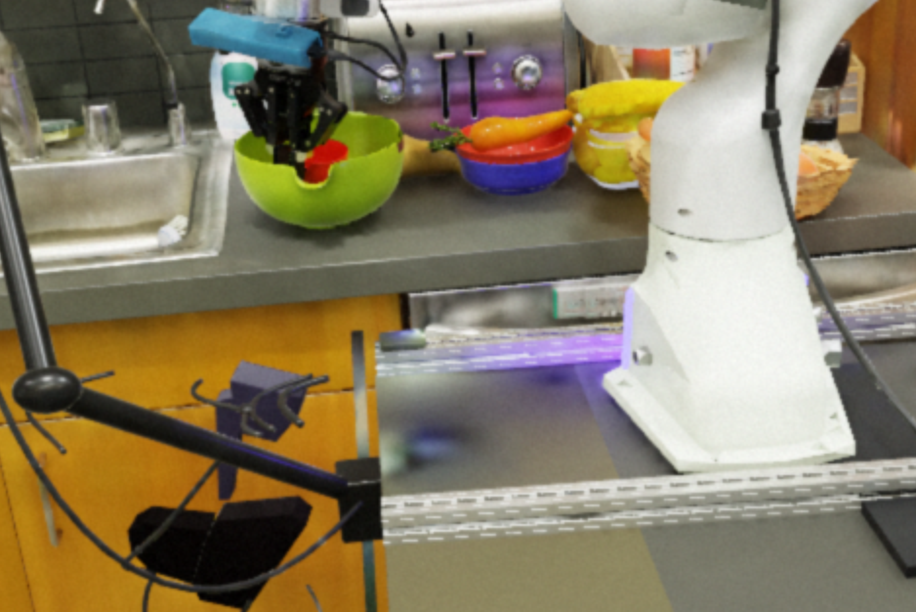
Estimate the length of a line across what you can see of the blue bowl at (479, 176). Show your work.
Physical size ≈ 12.2 cm
Opposite edges: (461, 173), (568, 166)
Size in the image = √((568 − 461)² + (173 − 166)²) = 107 px
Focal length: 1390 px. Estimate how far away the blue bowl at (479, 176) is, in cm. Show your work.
Depth = focal length × physical size ÷ size in the image = 1390 × 12.2 ÷ 107 = 158.5 cm
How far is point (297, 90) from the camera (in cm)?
146.2
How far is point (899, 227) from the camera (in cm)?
148.6
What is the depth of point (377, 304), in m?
1.479
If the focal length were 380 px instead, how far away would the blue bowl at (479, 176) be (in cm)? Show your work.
Depth = focal length × physical size ÷ size in the image = 380 × 12.2 ÷ 107 = 43.3 cm
